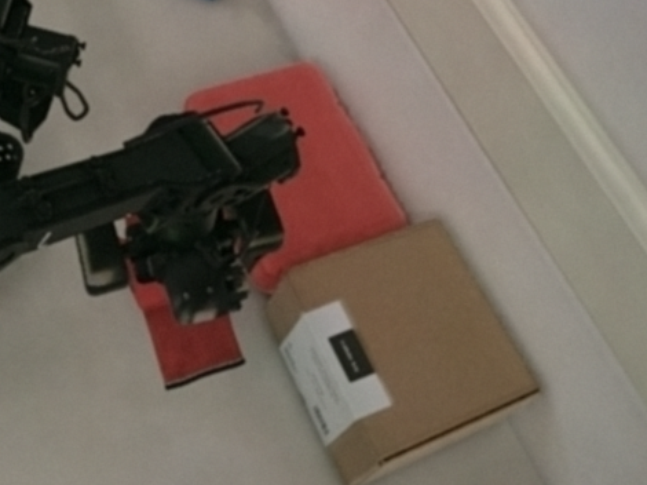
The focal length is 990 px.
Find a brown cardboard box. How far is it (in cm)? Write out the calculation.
Pixel: (454, 371)
Opposite edges: (353, 246), (446, 445)
Size in pixels = sqrt((446 - 353)**2 + (445 - 246)**2) = 220 px
Actual size ~ 24.2 cm
Distance = focal length * actual size / size in pixels = 990 * 24.2 / 220 = 108.9 cm
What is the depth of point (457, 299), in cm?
116.6
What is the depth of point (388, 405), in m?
1.082
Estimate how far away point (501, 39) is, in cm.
97.7
